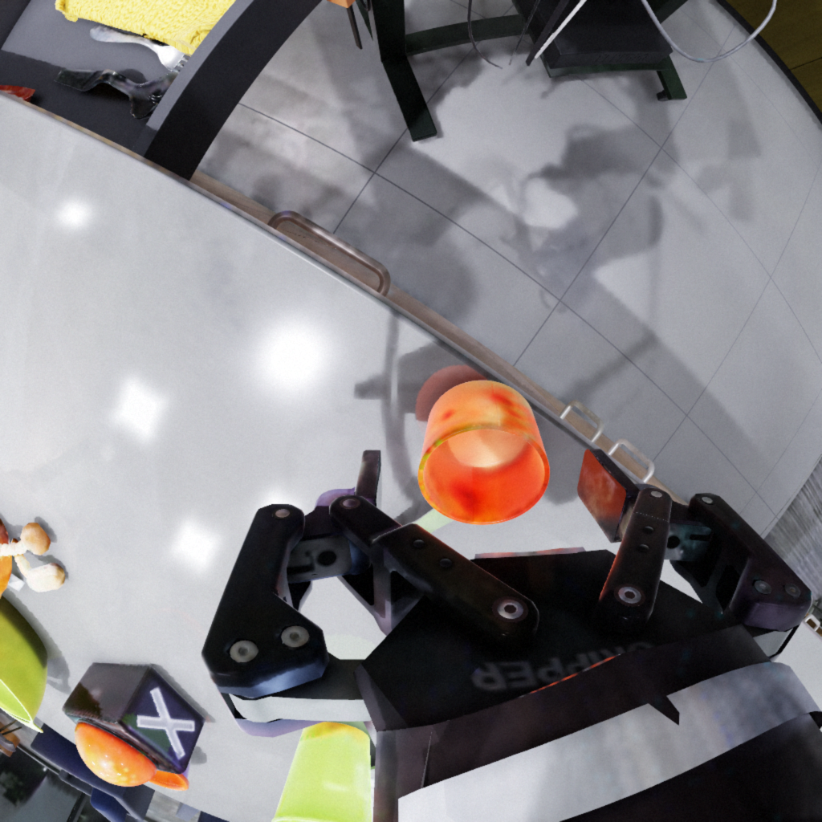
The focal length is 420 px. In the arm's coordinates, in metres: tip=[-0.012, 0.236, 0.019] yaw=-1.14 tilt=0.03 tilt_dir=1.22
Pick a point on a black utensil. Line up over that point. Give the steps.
Black utensil: at (144, 95)
Spot straight below the gripper: (470, 428)
Offset right in the picture ≈ -0.274 m
Offset up in the picture ≈ 0.263 m
Picture right, in the arm's axes = (cos(yaw), sin(yaw)) = (cos(-1.14), sin(-1.14)) = (0.418, -0.909)
Picture up, in the arm's axes = (-sin(yaw), cos(yaw)) = (0.909, 0.418)
Move = offset right · picture right + offset up · picture up = -0.274 · (0.418, -0.909) + 0.263 · (0.909, 0.418) = (0.125, 0.359) m
New position = tip + move = (-0.012, 0.236) + (0.125, 0.359) = (0.113, 0.595) m
Length of the move = √(0.125² + 0.359²) = 0.380 m
Lined up before the move (within 0.02 m)? 0.380 ≥ 0.02, so no
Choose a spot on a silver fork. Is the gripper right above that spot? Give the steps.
Silver fork: at (164, 54)
Spot straight below the gripper: (470, 428)
Offset right in the picture ≈ -0.260 m
Offset up in the picture ≈ 0.308 m
Picture right, in the arm's axes = (cos(yaw), sin(yaw)) = (cos(-1.14), sin(-1.14)) = (0.418, -0.909)
Picture up, in the arm's axes = (-sin(yaw), cos(yaw)) = (0.909, 0.418)
Move = offset right · picture right + offset up · picture up = -0.260 · (0.418, -0.909) + 0.308 · (0.909, 0.418) = (0.171, 0.365) m
New position = tip + move = (-0.012, 0.236) + (0.171, 0.365) = (0.159, 0.601) m
Length of the move = √(0.171² + 0.365²) = 0.403 m
Lined up (within 0.02 m)? 0.403 ≥ 0.02, so no
